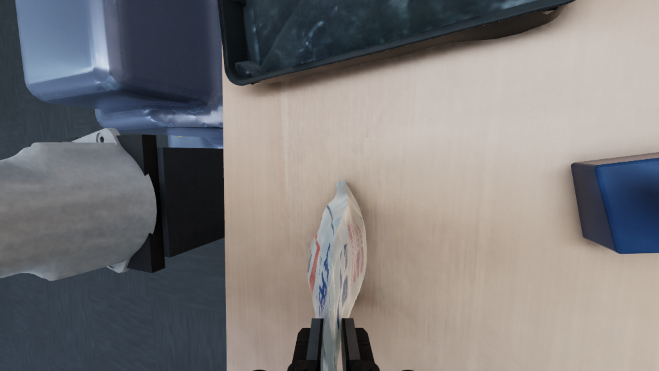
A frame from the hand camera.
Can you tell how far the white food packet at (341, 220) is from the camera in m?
0.169
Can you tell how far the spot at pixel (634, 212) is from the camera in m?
0.173
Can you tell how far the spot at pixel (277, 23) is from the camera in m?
0.281
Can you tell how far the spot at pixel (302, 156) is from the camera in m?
0.292
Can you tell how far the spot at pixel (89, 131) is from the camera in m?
1.555
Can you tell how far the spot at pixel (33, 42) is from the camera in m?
0.419
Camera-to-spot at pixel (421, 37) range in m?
0.209
